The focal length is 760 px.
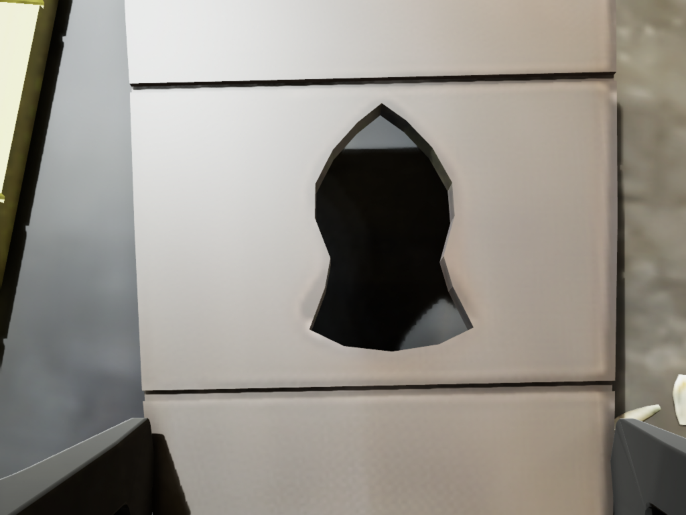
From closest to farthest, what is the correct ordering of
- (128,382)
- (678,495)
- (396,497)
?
(678,495) < (396,497) < (128,382)

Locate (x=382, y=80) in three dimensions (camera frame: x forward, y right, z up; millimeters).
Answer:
(139, 7, 32)

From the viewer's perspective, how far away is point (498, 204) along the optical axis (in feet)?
0.435

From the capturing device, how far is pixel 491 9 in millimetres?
140

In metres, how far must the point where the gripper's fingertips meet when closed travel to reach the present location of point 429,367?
0.016

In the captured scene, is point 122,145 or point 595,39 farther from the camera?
point 122,145

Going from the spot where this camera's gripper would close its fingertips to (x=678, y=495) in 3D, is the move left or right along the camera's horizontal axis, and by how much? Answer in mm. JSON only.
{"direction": "right", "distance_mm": 38}

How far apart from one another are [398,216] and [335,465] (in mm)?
76

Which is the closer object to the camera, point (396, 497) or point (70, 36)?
point (396, 497)

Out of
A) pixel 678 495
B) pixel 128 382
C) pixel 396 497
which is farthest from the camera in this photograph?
pixel 128 382

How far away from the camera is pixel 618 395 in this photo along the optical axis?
175 millimetres

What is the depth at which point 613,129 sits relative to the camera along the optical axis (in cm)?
13.5

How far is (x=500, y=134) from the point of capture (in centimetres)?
13.5

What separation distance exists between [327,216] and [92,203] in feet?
0.190

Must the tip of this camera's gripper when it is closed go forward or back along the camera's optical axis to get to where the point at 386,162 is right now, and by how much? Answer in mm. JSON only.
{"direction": "forward", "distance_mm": 63}

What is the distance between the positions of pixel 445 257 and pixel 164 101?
58 mm

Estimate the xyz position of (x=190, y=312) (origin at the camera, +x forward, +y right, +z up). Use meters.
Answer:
(0.129, -0.026, -0.009)

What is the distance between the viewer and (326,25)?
0.140 metres

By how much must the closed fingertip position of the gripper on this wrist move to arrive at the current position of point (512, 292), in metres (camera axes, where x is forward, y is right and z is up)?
(0.006, 0.022, 0.026)

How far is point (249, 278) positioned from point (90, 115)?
8.6 centimetres

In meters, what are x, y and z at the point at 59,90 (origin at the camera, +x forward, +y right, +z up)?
(0.191, -0.072, 0.042)

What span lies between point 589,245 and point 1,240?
13.2cm

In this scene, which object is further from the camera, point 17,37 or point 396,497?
point 17,37

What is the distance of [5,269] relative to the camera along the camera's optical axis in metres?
0.182

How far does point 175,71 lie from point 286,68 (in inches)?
0.80

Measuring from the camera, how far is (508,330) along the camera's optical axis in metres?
0.128

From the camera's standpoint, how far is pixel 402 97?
0.137 meters
